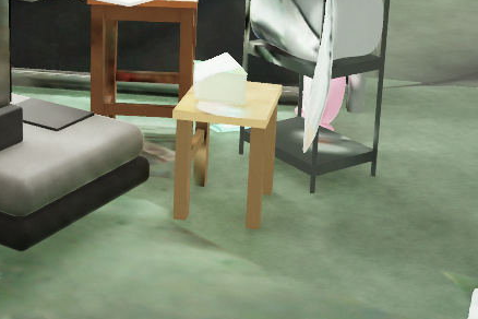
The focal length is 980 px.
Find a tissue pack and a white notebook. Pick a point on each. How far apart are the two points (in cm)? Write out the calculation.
Tissue pack: pixel (220, 69), depth: about 223.6 cm
White notebook: pixel (128, 0), depth: about 238.7 cm
Gap across the image: about 26.4 cm
Depth gap = 238.7 - 223.6 = 15.1 cm
Total distance = sqrt(gap across the image^2 + depth gap^2) = sqrt(26.4^2 + 15.1^2) = 30.4 cm
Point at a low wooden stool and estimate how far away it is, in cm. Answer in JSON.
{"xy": [260, 179], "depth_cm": 223.5}
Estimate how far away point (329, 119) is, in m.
2.86
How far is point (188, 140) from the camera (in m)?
2.26
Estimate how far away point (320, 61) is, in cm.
233.7
